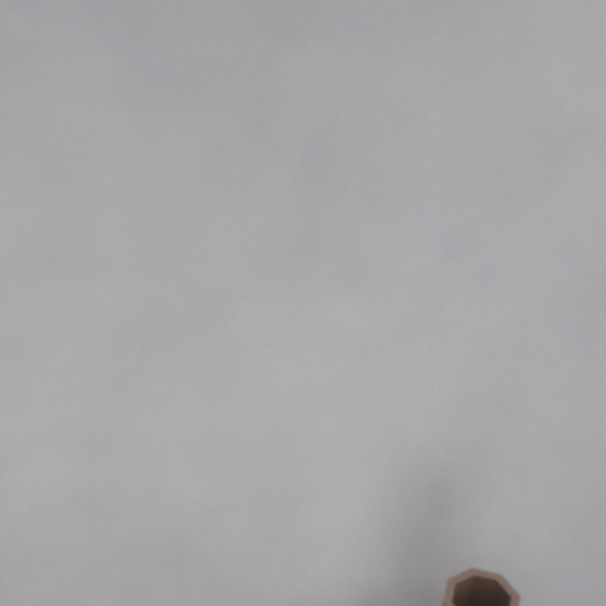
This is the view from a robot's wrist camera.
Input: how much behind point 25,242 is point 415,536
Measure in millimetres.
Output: 49 millimeters more distance.
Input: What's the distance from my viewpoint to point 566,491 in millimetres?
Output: Maybe 228 millimeters.
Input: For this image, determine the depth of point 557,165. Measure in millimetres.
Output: It's roughly 181 millimeters from the lens.
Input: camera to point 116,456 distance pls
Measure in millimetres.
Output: About 218 millimeters from the camera.
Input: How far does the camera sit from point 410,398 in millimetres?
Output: About 211 millimeters from the camera.
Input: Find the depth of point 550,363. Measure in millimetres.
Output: About 207 millimeters from the camera.
